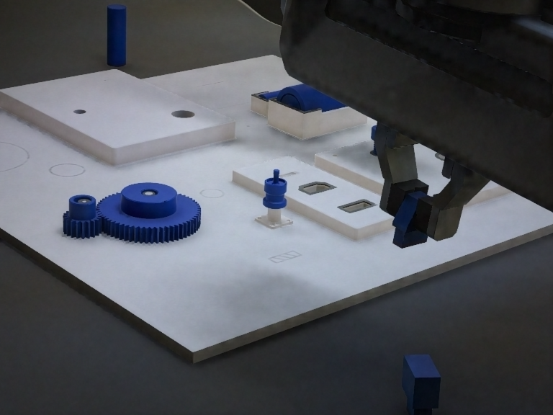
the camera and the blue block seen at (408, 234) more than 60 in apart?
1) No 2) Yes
1) No
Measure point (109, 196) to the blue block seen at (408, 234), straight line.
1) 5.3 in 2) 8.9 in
2) 8.9 in
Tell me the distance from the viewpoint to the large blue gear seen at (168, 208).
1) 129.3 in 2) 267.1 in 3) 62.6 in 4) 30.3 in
4) 30.3 in
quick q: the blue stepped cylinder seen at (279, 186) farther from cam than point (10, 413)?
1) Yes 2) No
1) Yes
